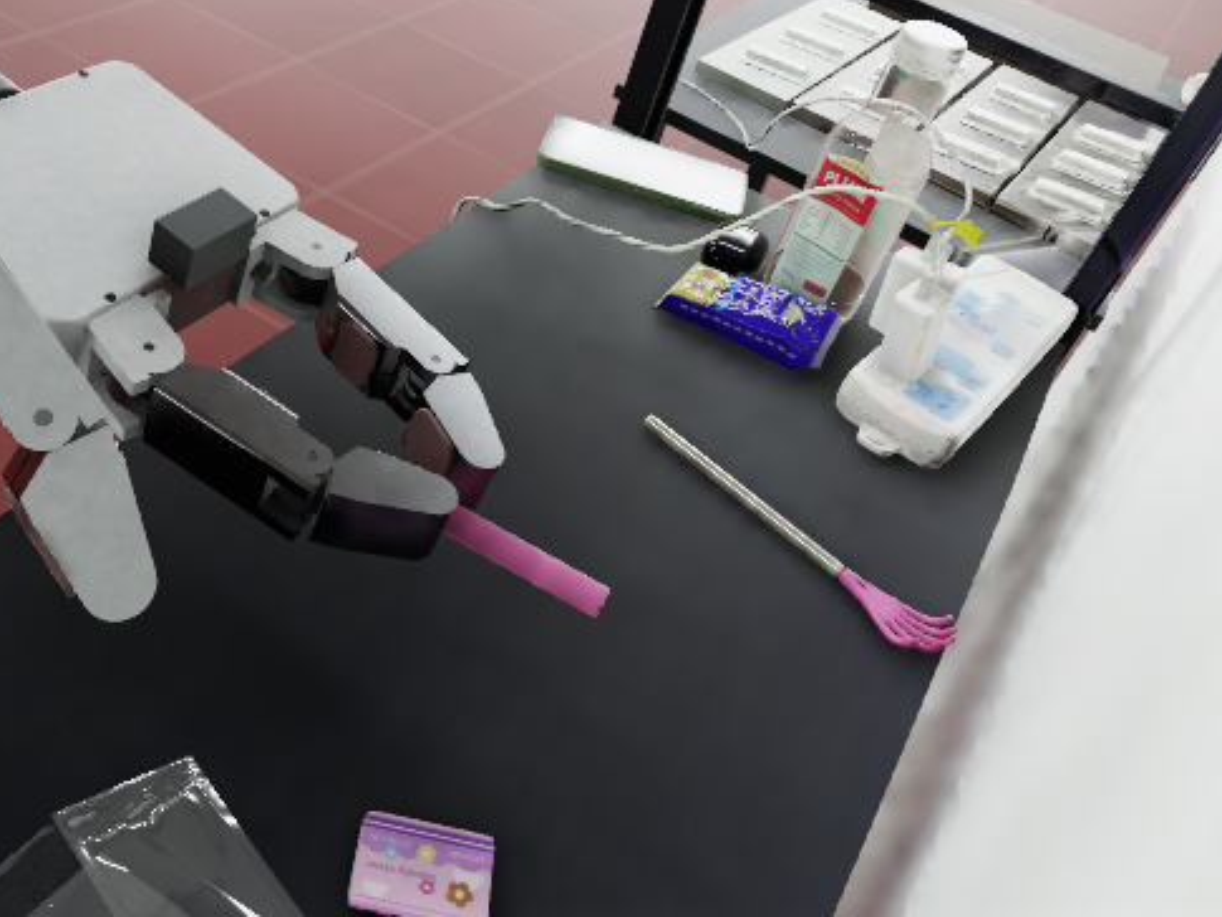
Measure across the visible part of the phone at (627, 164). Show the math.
Real size ~ 16.1 cm
Edge pixels: (544, 139), (745, 201)
Size in pixels = sqrt((745 - 544)**2 + (201 - 139)**2) = 210 px
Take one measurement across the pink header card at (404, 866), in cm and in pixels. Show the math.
Real size ~ 5.4 cm
Edge pixels: (358, 857), (491, 884)
Size in pixels = sqrt((491 - 358)**2 + (884 - 857)**2) = 136 px
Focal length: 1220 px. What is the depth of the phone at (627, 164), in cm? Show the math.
Distance from the camera = focal length * real size / size in pixels = 1220 * 16.1 / 210 = 93.5 cm
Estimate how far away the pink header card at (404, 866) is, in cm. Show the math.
Distance from the camera = focal length * real size / size in pixels = 1220 * 5.4 / 136 = 48.4 cm
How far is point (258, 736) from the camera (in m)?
0.516
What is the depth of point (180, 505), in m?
0.603
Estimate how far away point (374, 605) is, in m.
0.581
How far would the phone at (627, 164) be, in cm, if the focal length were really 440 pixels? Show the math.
Distance from the camera = focal length * real size / size in pixels = 440 * 16.1 / 210 = 33.7 cm
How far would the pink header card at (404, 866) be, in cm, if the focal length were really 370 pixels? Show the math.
Distance from the camera = focal length * real size / size in pixels = 370 * 5.4 / 136 = 14.7 cm
